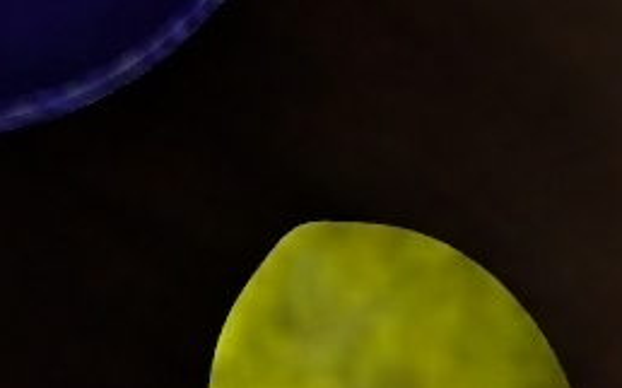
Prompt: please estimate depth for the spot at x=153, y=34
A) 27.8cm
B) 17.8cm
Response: B)

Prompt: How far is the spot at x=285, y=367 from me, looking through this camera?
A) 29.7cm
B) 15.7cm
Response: B)

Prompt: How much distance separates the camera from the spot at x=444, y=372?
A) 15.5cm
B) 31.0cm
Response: A)

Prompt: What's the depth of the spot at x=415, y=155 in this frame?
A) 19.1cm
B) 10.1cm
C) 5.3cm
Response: A)

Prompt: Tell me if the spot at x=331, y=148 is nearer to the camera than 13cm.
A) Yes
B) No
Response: B)

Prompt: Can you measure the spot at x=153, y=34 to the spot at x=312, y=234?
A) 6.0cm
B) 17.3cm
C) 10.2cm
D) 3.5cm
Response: D)

